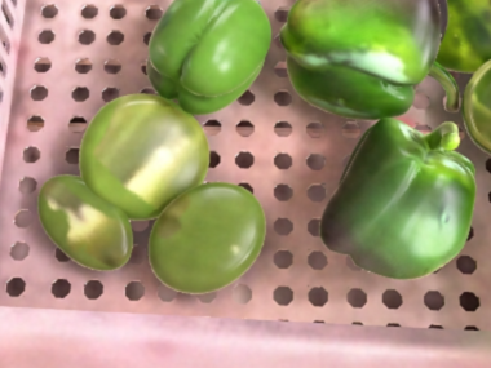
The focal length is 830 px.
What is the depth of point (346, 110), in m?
0.478
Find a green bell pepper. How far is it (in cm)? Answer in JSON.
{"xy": [204, 57], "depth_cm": 45.7}
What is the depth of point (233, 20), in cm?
46.7
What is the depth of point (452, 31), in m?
0.500
